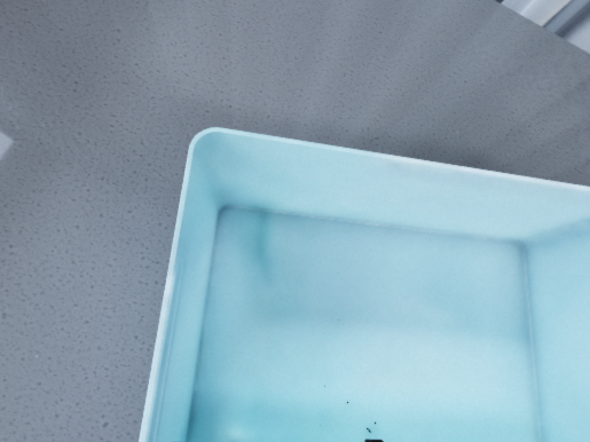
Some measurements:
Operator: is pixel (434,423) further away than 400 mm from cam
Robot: No.
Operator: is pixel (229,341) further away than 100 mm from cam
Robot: Yes.
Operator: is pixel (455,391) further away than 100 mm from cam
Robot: Yes.
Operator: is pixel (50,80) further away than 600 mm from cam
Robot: No.
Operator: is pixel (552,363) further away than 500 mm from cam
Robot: No.
